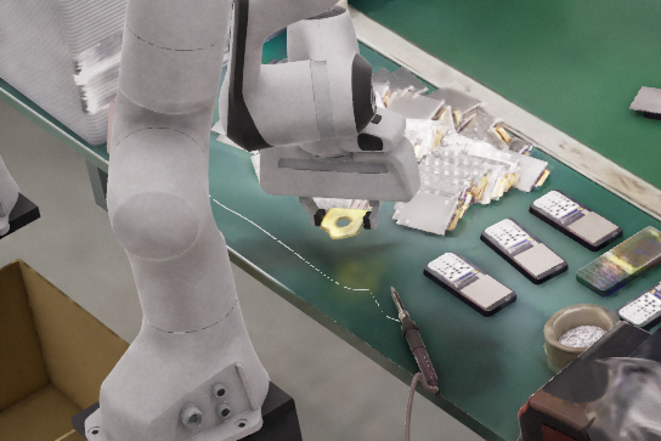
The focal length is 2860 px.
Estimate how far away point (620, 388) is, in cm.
314.1
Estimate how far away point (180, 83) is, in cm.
305.3
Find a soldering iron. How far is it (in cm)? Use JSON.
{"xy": [408, 334], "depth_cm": 340.7}
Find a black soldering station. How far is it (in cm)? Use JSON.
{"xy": [548, 403], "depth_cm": 315.1}
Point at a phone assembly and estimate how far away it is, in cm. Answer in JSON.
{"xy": [518, 252], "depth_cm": 352.4}
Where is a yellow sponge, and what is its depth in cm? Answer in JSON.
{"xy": [329, 216], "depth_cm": 356.5}
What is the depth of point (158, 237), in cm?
307.6
